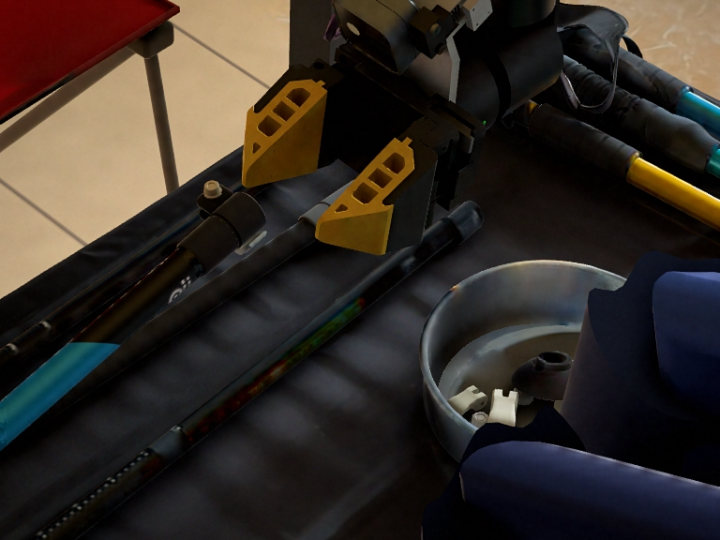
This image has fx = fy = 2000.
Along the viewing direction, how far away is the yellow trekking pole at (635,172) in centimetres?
126.6 centimetres
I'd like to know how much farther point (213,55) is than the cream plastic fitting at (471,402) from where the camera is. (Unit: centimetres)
106.0 centimetres
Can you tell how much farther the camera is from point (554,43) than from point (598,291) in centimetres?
68.3 centimetres
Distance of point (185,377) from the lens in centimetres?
115.4 centimetres
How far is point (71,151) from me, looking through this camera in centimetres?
206.3 centimetres
